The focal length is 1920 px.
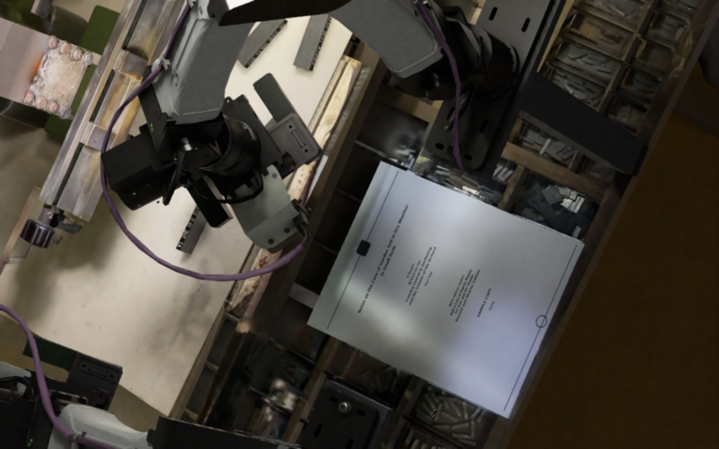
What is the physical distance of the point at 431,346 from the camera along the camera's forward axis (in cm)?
231.4

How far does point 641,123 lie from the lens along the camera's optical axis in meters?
2.265

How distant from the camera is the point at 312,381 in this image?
2.361 meters

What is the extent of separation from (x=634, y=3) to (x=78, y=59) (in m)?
0.690

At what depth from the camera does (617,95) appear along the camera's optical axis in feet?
7.498

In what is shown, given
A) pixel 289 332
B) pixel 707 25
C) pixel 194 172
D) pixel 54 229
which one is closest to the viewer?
pixel 194 172

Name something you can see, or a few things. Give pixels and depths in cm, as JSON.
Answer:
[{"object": "white printed paper sheet", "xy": [409, 263], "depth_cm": 233.8}, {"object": "grey metal bar", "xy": [304, 56], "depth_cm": 206.8}]

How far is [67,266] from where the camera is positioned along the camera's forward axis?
217.9cm

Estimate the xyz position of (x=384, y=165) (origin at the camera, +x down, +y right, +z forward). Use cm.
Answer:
(-7.2, 3.1, 236.7)

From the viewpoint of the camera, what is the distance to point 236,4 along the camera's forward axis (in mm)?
1571

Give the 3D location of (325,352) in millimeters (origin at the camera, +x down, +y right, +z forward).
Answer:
(158, -42, 2360)

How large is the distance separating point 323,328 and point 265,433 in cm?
15.6

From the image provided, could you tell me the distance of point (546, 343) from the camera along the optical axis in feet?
7.437

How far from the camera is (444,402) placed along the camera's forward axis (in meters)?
2.326

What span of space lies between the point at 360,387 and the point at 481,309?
7.38 inches

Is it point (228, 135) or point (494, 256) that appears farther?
point (494, 256)

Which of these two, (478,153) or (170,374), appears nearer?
(478,153)

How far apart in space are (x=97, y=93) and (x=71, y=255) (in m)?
0.245
